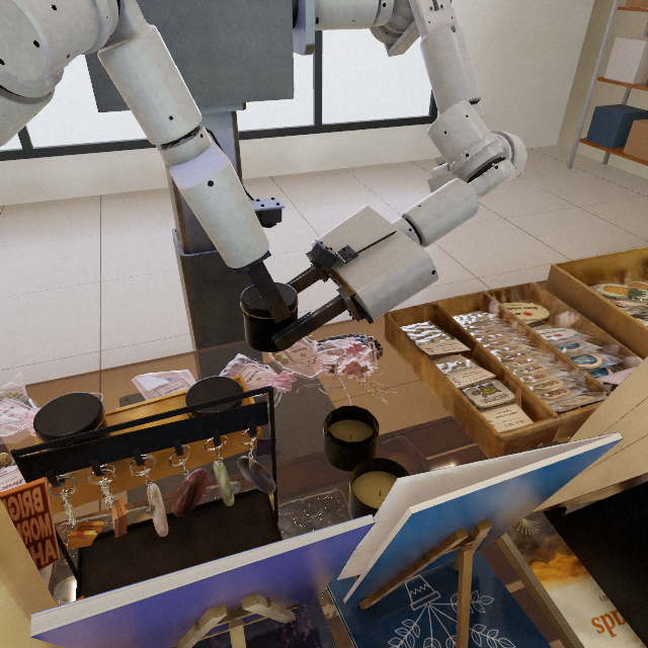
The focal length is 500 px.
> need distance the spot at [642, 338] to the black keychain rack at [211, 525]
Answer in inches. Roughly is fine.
Straight line: 24 inches.
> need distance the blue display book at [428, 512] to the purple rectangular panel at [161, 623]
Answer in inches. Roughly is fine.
Straight line: 6 inches.
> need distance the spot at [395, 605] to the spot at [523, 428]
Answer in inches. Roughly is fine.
Straight line: 10 inches.
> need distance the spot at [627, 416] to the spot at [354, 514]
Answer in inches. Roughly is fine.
Straight line: 11 inches.
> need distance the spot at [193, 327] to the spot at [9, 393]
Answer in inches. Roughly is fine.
Straight line: 16 inches.
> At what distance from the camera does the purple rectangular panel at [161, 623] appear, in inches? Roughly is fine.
The depth is 11 inches.
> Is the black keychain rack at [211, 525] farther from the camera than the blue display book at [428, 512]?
Yes.
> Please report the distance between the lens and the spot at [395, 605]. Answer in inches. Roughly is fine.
17 inches from the camera.
